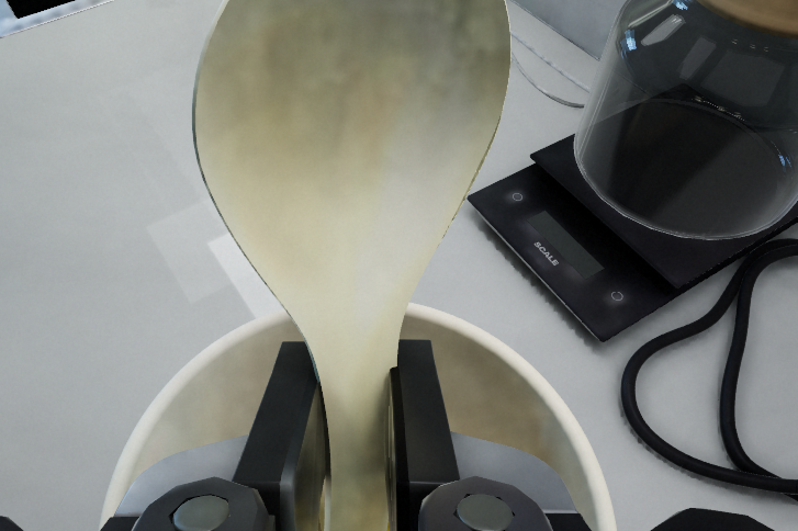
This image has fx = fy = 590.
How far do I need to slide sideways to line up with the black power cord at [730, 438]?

right 17.2 cm

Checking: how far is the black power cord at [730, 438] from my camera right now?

28.2 cm

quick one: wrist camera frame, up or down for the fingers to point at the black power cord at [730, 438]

down

